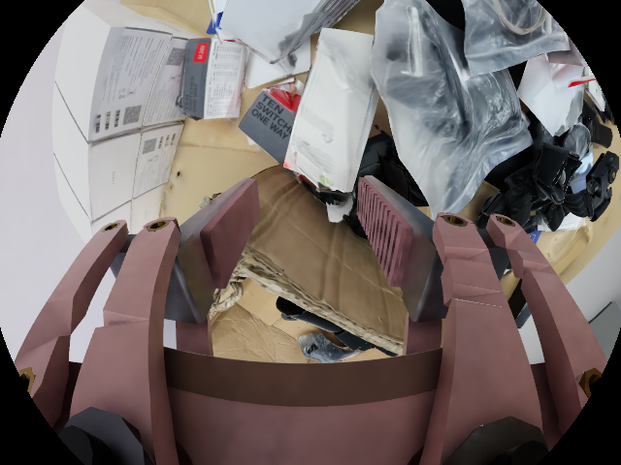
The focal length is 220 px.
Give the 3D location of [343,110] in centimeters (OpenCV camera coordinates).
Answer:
(1.9, -6.9, 11.4)

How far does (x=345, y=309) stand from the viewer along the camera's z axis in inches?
5.21

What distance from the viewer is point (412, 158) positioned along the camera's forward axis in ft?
0.34

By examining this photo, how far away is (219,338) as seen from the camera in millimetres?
388

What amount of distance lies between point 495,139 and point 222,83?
266 millimetres

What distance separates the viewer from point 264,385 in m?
0.02

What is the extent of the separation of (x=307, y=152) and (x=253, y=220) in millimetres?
56

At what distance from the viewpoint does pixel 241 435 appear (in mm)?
13

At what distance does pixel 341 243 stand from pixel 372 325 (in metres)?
0.09

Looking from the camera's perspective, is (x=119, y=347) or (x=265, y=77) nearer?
(x=119, y=347)

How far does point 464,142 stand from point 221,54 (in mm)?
245

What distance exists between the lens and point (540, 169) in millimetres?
118

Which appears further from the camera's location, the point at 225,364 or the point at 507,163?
the point at 507,163

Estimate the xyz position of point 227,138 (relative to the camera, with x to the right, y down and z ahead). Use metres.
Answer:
(-0.113, -0.129, 0.273)

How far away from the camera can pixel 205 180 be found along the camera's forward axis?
32.0 centimetres

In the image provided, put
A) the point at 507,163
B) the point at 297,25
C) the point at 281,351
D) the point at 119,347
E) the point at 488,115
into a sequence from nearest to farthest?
the point at 119,347 → the point at 488,115 → the point at 297,25 → the point at 507,163 → the point at 281,351

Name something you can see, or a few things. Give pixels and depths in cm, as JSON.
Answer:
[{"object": "white box", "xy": [90, 166], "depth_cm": 15.8}, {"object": "white small carton", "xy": [332, 155], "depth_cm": 12.4}, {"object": "black head strap mount", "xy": [551, 212], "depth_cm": 15.3}, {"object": "grey red carton", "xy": [204, 75], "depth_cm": 18.0}]

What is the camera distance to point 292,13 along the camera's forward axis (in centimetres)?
12.7
